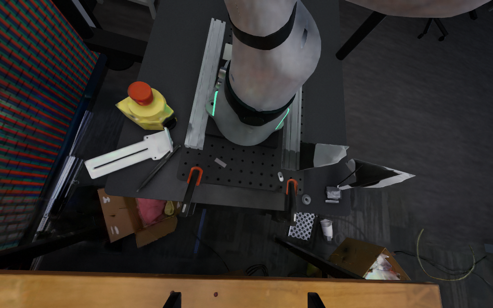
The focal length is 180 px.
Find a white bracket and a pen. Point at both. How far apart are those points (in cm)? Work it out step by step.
White bracket: at (162, 139), depth ≈ 39.9 cm
Pen: at (162, 164), depth ≈ 38.1 cm
Gap across the image ≈ 5.7 cm
Depth gap = 39.9 − 38.1 = 1.8 cm
Straight-line distance = √(gap across the image² + depth gap²) = √(5.7² + 1.8²) = 6.0 cm
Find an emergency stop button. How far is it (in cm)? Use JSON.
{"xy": [145, 99], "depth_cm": 32.4}
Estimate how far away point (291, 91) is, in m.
0.229
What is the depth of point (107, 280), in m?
0.307
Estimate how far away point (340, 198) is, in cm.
45.8
